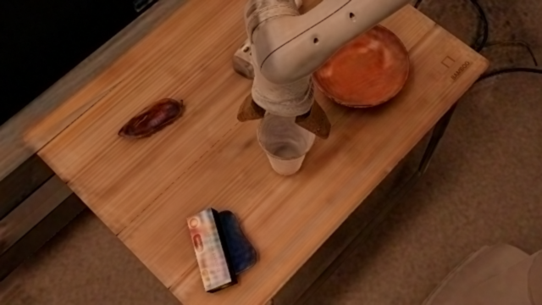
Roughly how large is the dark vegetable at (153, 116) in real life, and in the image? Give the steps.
Actual size ~ 14.5 cm
Endpoints: (120, 135), (182, 100)
Size in pixels = sqrt((182 - 120)**2 + (135 - 100)**2) = 71 px
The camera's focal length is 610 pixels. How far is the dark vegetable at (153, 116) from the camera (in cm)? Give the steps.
Depth = focal length * actual size / size in pixels = 610 * 14.5 / 71 = 124.6 cm
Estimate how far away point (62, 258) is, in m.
1.609
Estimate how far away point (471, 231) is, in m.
1.617
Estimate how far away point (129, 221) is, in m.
1.181
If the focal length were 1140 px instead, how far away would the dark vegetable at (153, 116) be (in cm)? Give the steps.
Depth = focal length * actual size / size in pixels = 1140 * 14.5 / 71 = 232.8 cm
